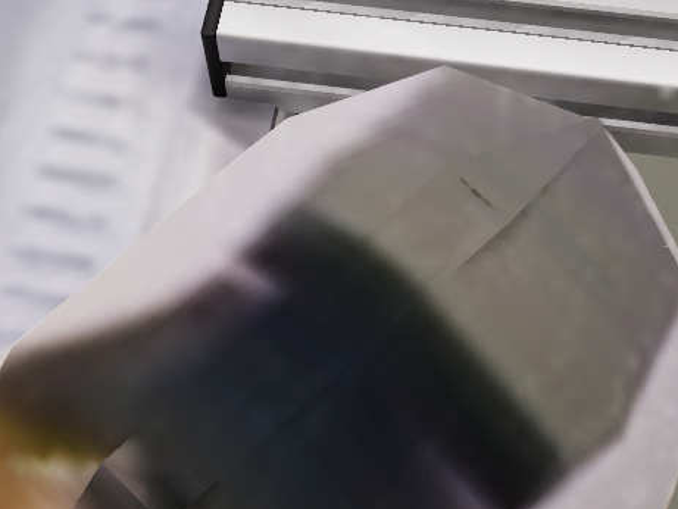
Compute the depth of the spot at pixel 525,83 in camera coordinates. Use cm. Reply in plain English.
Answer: Somewhere near 60.8 cm.
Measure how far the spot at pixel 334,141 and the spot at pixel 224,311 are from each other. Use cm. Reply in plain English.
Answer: That's roughly 3.9 cm.
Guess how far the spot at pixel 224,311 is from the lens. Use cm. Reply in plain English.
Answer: I'd say 42.7 cm.
